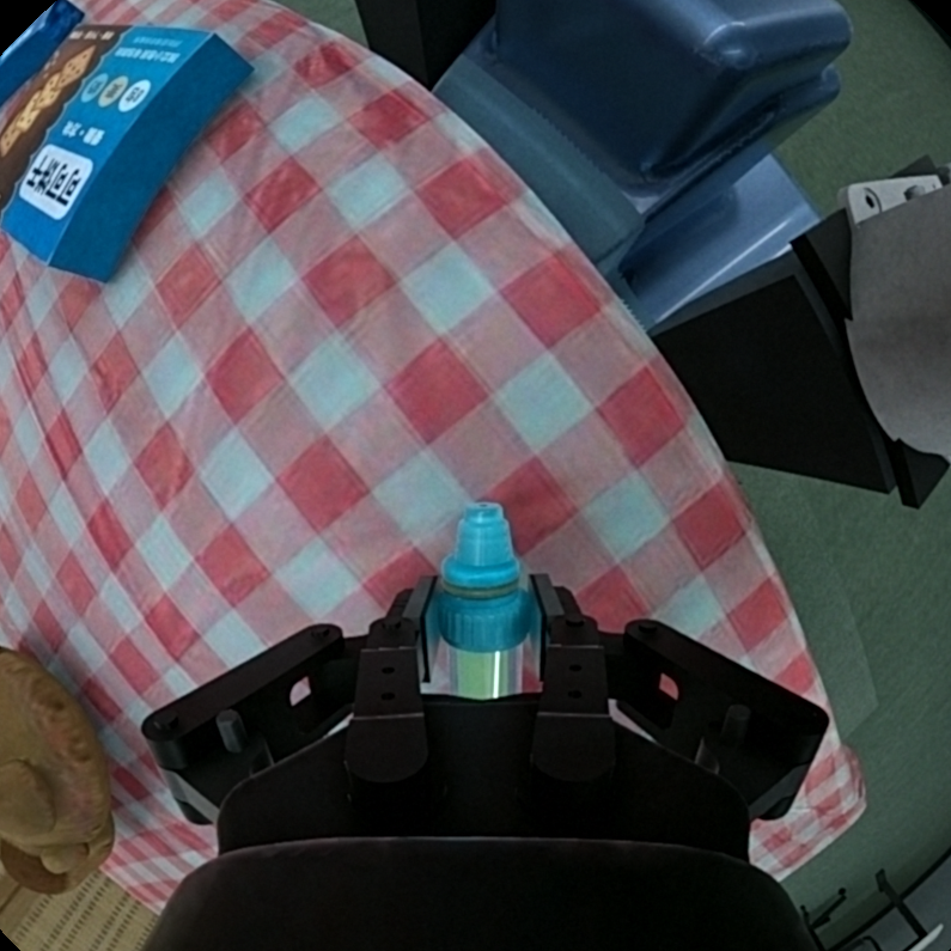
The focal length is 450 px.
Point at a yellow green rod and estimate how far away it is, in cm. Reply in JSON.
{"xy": [470, 585], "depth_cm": 13.2}
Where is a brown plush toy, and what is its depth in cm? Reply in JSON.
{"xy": [41, 735], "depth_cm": 13.6}
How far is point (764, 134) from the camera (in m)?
0.22
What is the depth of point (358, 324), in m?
0.17
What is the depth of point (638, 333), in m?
0.17
